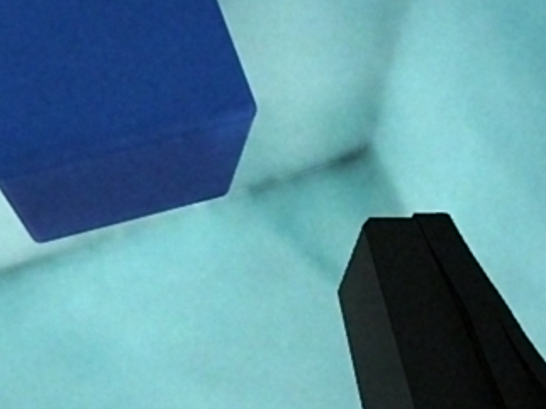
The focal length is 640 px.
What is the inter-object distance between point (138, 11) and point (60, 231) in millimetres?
38

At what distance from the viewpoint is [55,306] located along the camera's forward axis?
0.741 feet

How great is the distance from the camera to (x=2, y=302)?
22.6 cm

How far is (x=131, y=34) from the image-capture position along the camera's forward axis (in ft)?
0.257

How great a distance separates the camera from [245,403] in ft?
0.720

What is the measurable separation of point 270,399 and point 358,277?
0.421ft

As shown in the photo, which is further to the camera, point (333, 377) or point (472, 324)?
point (333, 377)

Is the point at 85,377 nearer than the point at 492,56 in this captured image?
No

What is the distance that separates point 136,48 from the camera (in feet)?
0.256

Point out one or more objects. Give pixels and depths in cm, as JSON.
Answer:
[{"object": "blue cube", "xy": [136, 31], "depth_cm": 7.9}]

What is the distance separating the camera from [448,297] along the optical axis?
0.306 ft

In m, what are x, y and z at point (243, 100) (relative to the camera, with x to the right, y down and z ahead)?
(-0.004, -0.013, 0.078)

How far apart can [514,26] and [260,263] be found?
14.1 cm

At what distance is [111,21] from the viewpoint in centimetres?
7.9

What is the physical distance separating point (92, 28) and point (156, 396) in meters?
0.166

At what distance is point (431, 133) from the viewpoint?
0.159 metres

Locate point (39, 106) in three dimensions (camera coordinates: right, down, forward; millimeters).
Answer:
(-28, -12, 73)
